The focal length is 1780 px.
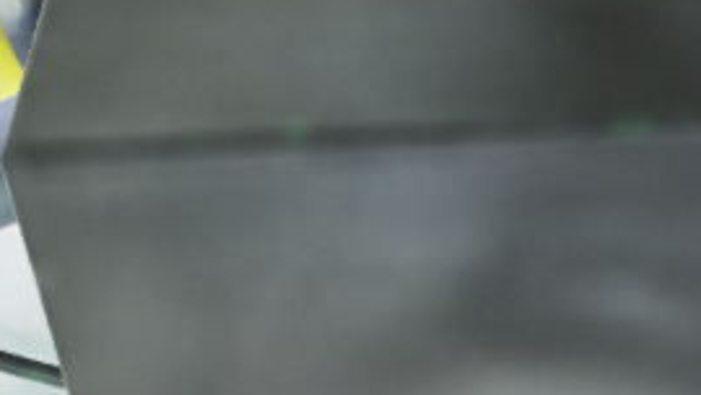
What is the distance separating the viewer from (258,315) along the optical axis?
4.06 inches

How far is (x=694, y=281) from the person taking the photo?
0.328ft

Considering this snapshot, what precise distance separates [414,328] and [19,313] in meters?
0.33

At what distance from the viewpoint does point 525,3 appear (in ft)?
0.33

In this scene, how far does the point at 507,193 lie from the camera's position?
0.315 ft

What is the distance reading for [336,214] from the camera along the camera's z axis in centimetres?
9.7

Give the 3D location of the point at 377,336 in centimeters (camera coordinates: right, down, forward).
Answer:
(0.2, 0.8, 10.4)

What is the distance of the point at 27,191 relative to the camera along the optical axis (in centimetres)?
9.7

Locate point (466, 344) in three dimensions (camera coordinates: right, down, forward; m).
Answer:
(0.007, 0.009, 0.104)

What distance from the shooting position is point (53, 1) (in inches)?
4.18

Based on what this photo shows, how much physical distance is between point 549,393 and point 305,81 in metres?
0.03

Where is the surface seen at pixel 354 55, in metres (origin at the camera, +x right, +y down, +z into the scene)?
(0.000, -0.008, 0.099)

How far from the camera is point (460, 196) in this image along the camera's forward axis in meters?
0.10

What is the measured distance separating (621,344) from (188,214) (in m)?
0.03

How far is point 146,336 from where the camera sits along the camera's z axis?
0.344 feet
